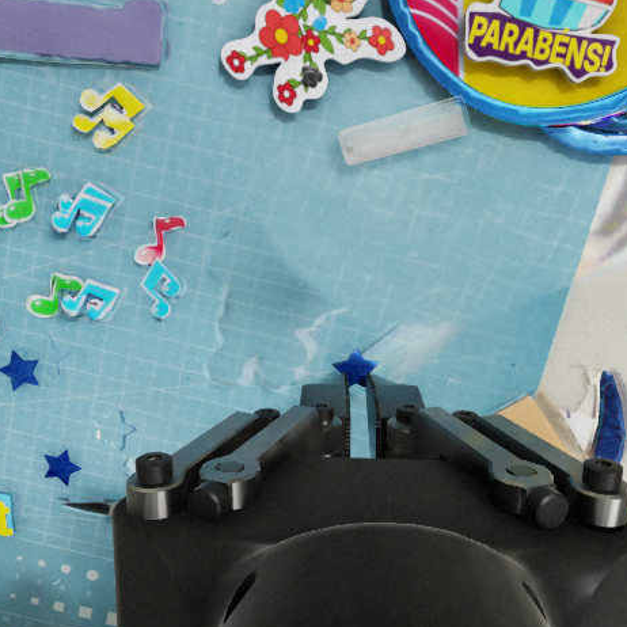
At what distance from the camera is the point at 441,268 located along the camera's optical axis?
0.26m

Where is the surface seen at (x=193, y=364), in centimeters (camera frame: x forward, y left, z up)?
(26.9, 4.5, -1.9)

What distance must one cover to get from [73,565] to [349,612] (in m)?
0.24

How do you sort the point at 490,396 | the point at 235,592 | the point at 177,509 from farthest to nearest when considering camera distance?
the point at 490,396 > the point at 177,509 > the point at 235,592

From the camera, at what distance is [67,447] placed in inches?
10.93

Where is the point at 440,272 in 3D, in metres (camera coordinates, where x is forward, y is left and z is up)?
(0.259, -0.045, 0.015)

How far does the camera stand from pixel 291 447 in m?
0.15

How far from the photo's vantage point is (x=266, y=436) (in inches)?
5.67

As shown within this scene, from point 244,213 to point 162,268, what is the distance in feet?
0.12

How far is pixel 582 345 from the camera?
0.870 feet

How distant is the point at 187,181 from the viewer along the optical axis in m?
0.25

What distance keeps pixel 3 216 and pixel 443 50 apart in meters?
0.16

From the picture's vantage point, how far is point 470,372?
0.27 meters

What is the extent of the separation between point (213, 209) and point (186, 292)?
1.25 inches

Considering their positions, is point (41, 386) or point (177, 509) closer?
point (177, 509)

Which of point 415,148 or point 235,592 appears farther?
point 415,148

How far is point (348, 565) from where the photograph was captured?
3.49 inches
